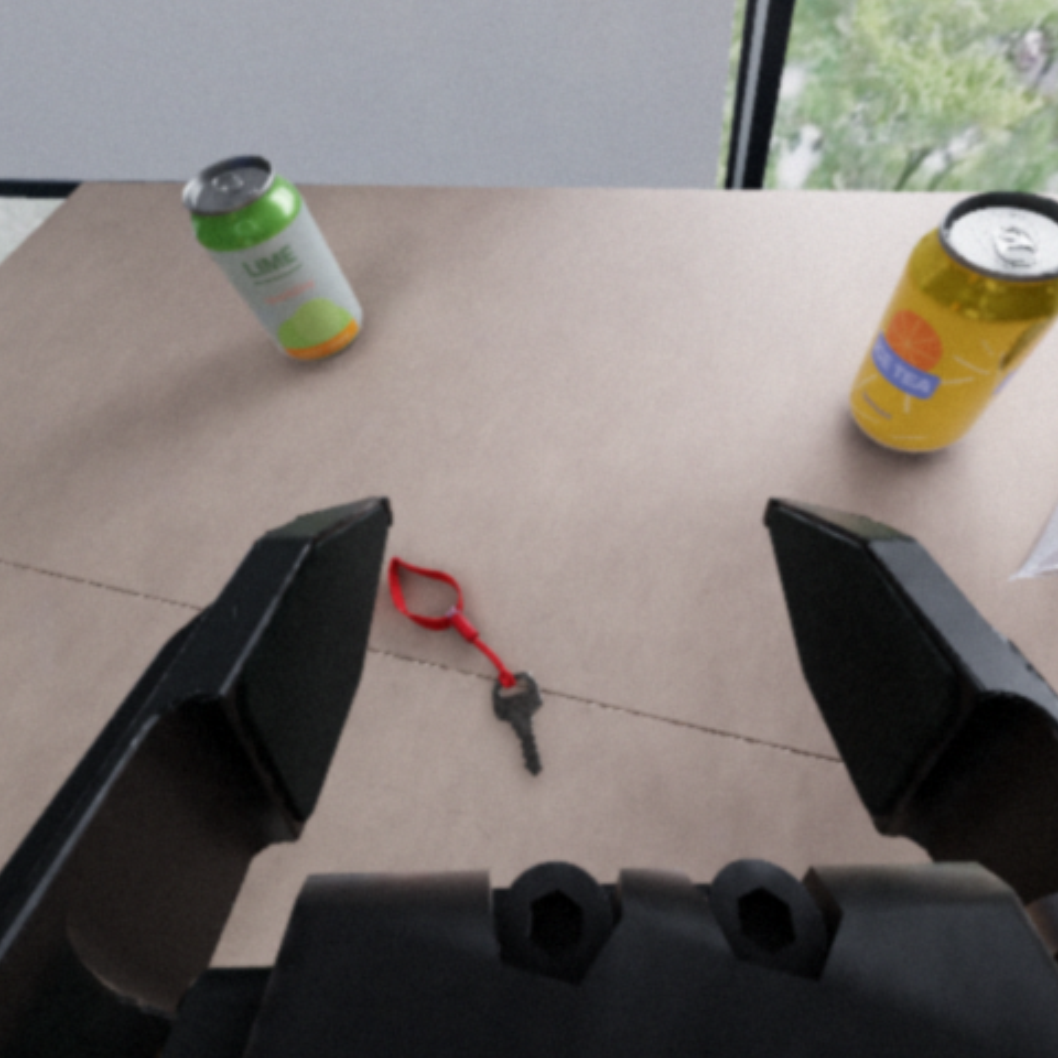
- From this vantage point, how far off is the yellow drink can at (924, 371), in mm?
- approx. 265 mm
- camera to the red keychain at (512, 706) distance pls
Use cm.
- approx. 27.8 cm
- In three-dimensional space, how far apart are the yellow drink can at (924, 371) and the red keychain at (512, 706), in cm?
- approx. 25.0 cm
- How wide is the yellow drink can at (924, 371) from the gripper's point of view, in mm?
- approx. 67 mm
